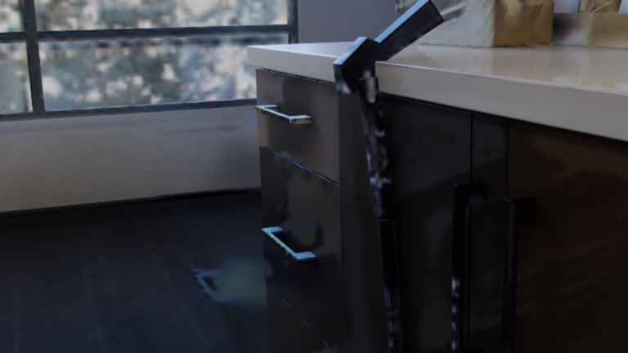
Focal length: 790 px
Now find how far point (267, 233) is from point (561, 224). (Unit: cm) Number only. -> 87.2
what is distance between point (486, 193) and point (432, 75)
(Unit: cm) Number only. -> 15.8
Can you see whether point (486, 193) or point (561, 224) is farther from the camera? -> point (486, 193)
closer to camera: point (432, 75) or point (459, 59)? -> point (432, 75)
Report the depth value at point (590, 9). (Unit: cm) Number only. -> 129.8
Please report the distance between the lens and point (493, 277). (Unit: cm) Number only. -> 84.0
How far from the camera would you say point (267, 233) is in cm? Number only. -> 153.3
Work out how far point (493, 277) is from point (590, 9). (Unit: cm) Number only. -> 65.2
